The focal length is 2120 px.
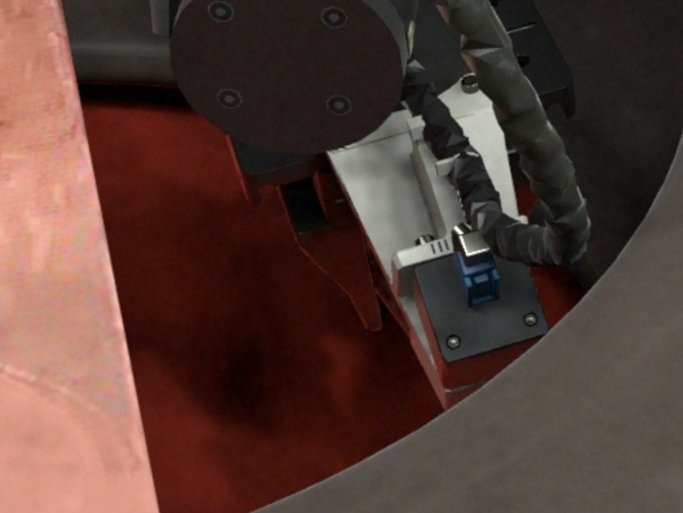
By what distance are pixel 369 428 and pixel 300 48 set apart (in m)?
0.232

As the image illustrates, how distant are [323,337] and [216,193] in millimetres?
90

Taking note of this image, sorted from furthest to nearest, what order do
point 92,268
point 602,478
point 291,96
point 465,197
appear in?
point 465,197, point 291,96, point 92,268, point 602,478

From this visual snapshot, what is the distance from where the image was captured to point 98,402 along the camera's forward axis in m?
0.411

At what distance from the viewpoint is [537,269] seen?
30.04 inches

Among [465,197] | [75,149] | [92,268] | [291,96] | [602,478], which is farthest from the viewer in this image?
[465,197]

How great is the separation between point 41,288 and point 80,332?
16mm

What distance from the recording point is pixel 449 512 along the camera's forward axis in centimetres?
40.1

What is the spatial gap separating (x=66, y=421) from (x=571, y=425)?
0.098m

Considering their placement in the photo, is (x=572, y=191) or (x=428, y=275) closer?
(x=572, y=191)

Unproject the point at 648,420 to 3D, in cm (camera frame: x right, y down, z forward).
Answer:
(6.0, 3.2, 41.3)

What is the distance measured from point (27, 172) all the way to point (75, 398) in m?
0.070

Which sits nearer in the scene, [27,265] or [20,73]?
[27,265]

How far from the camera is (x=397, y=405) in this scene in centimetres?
71.5

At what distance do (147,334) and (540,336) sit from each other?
8.85 inches

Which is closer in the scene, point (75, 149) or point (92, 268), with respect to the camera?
point (92, 268)

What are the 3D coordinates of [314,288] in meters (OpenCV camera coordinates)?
(-0.010, 0.012, 0.759)

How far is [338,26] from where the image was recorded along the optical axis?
1.625 feet

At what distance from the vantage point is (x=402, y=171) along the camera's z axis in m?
0.596

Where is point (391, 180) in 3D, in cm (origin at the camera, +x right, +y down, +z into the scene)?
(1.4, -2.1, 59.5)

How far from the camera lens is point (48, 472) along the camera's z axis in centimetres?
39.8

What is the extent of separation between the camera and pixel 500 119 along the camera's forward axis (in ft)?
1.442

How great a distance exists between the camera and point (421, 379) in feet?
2.373
